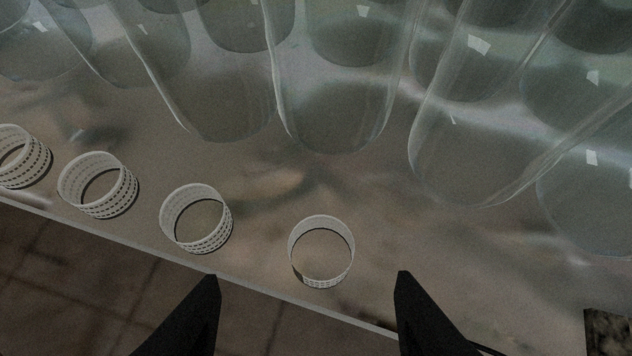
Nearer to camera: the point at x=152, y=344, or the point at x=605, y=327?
point at x=152, y=344
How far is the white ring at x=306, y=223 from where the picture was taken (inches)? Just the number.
6.9
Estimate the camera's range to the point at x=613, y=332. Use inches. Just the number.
6.2
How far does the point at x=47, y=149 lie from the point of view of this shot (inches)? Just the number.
8.2
